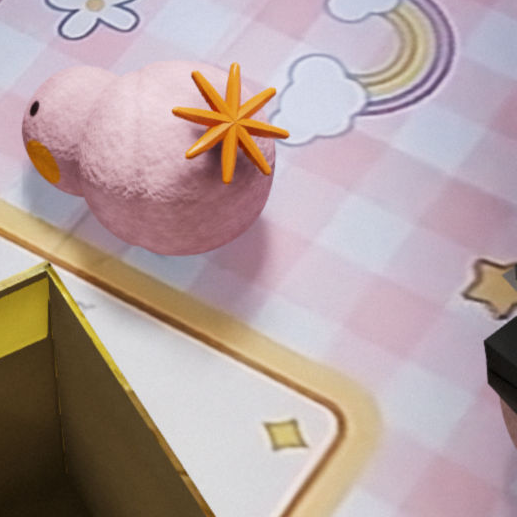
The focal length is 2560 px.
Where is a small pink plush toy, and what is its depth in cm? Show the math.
Position in the image: (113, 143)
Edge pixels: (29, 158), (276, 158)
Apparent size = 276 - 29 = 247 px
Physical size ≈ 8.8 cm
Depth = focal length × physical size / apparent size = 2560 × 8.8 / 247 = 91.2 cm
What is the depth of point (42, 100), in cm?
88.4
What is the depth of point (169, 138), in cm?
84.3
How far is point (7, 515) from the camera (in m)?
0.824
